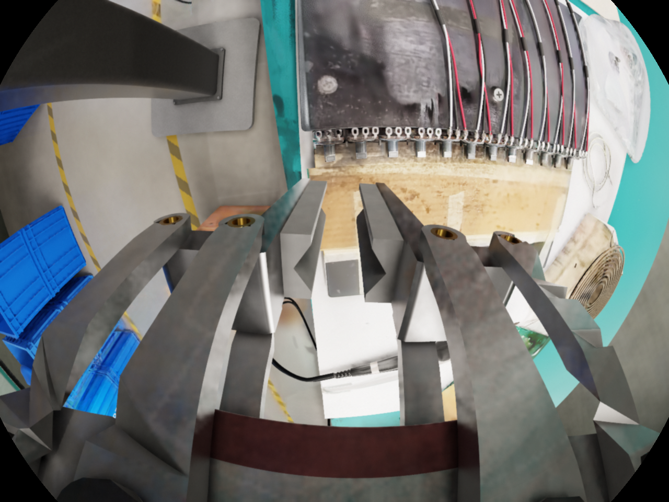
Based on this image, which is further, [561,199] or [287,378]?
[287,378]

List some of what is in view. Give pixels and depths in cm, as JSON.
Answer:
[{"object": "potentiometer", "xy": [332, 135], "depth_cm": 12.1}]

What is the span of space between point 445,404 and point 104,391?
5.446ft

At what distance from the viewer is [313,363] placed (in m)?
1.415

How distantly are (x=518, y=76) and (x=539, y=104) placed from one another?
0.024 meters

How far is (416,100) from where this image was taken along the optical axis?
110 mm

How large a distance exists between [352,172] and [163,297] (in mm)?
1382

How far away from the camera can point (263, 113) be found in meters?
0.787

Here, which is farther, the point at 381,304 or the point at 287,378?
the point at 287,378

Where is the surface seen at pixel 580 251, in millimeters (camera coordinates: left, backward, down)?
(-243, -172, 1)

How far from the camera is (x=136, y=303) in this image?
1154 mm

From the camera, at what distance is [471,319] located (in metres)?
0.027

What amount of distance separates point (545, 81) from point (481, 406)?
0.612 ft

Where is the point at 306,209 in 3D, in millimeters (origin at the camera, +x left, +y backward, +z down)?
(8, -77, -12)

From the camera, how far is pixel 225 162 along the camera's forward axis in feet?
2.818

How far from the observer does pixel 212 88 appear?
65.8 centimetres

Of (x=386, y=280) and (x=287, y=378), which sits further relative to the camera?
(x=287, y=378)

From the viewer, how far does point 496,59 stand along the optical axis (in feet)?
0.314
